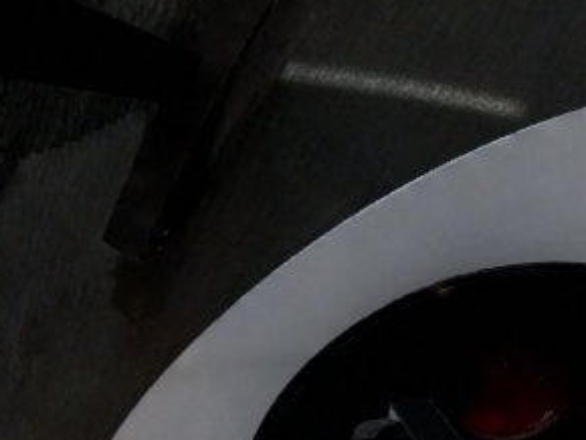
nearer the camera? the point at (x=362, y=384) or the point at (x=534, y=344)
the point at (x=534, y=344)
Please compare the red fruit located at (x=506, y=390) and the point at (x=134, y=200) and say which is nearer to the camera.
the red fruit located at (x=506, y=390)
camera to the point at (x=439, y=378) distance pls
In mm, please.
186 mm
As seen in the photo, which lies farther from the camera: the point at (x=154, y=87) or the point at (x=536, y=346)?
the point at (x=154, y=87)
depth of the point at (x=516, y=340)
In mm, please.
145 mm
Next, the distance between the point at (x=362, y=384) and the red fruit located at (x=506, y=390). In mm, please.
56 mm
